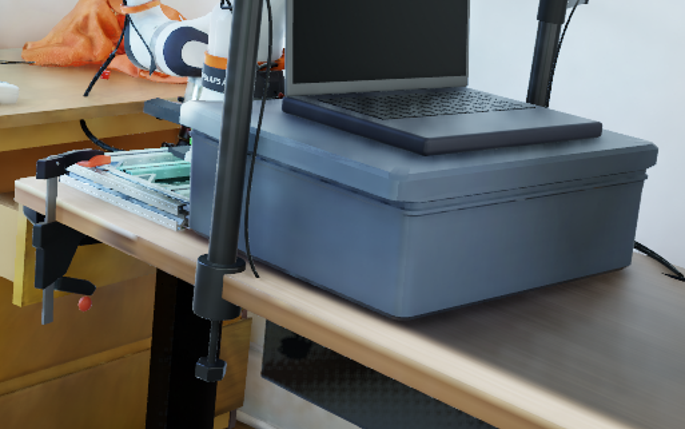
Q1. Need to know the nearer one: the storage tub at <342, 218> or the laptop computer at <373, 10>. Answer in JSON.
A1. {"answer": "storage tub"}

Q2. Please tell me whether the surface at <261, 169> or the surface at <510, 51> is farther from the camera. Answer in JSON.
A2. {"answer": "surface at <510, 51>"}

Q3. Please tell me the depth of the surface at <602, 76> as seen from the camera. Answer in feet. Answer in JSON.
A3. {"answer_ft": 7.6}

Q4. What's the distance from my viewpoint to the surface at <314, 426>? Answer in feet. Answer in JSON.
A4. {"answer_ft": 9.3}

Q5. What's the z-distance of the surface at <598, 213> from the camera? Answer in feet. Answer in JSON.
A5. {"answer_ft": 5.6}

Q6. At what distance from the camera does the surface at <526, 261> appear? Answer in feet. Answer in JSON.
A6. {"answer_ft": 5.3}

Q7. I want to know how far the surface at <314, 426> is from the laptop computer at <373, 10>. Answer in feet. Answer in JSON.
A7. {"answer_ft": 4.3}

